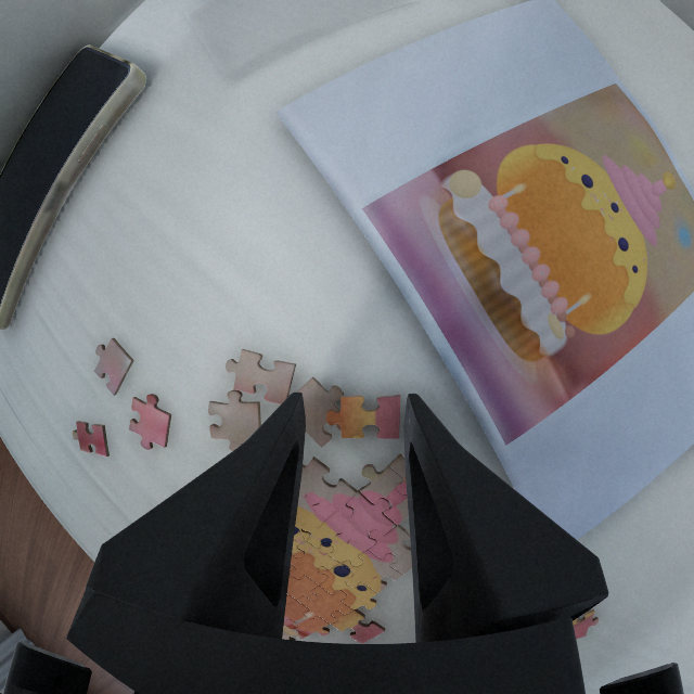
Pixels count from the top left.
what is distance of the black smartphone seen at [53, 127] to the camera
Measure in cm.
12.2 centimeters
Find how much deeper pixel [14, 423] is than pixel [670, 138] in this image. Measure in cm.
5.2 centimeters
What is the depth value of pixel [605, 473]? Measure in cm.
11.0 centimeters
Along the viewing direction, how far away is pixel [242, 232]? Measure in cm.
12.5 centimeters
Which is closer: pixel [11, 180], pixel [35, 482]?
Pixel [11, 180]
what is distance of pixel [268, 448] to the camera
Measure in cm.
7.4 centimeters
